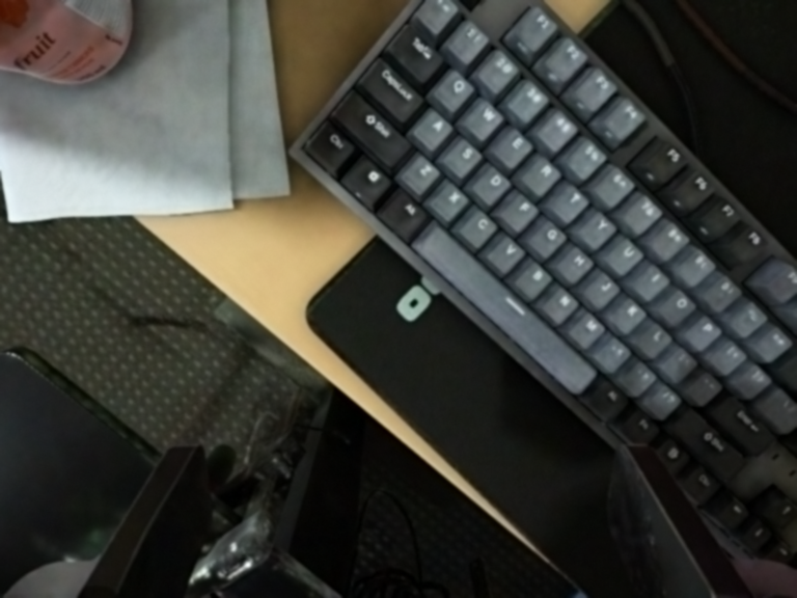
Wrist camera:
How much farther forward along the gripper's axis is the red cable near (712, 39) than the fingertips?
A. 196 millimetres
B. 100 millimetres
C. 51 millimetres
A.
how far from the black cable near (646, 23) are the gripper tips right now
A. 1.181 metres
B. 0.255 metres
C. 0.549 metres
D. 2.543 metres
B.
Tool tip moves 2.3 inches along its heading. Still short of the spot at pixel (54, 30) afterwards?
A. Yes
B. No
A.
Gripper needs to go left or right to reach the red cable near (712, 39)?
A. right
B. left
A.
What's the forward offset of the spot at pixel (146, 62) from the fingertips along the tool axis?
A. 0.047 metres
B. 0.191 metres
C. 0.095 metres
B.
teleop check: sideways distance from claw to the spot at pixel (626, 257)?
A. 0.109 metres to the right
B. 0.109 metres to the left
A.
